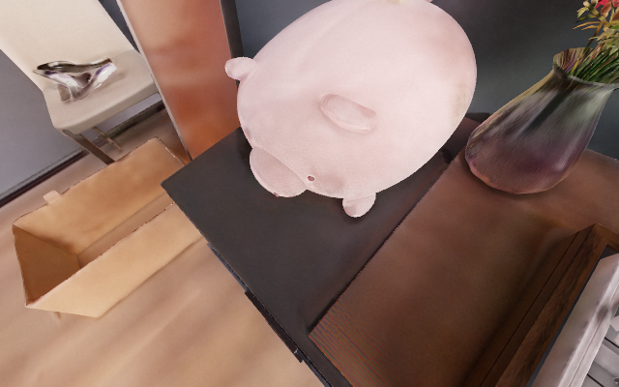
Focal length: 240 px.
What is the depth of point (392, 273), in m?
0.255
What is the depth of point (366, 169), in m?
0.236
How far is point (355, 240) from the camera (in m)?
0.303
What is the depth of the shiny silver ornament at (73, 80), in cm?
90.0
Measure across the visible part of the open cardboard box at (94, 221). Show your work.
Real size ≈ 48.6 cm
Opposite edges: (68, 188), (142, 281)
Size in the image = √((142 − 68)² + (281 − 188)²) = 119 px
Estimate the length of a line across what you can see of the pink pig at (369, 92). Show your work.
Real size ≈ 26.7 cm
Opposite edges: (250, 164), (466, 34)
Size in the image = √((466 − 250)² + (164 − 34)²) = 252 px
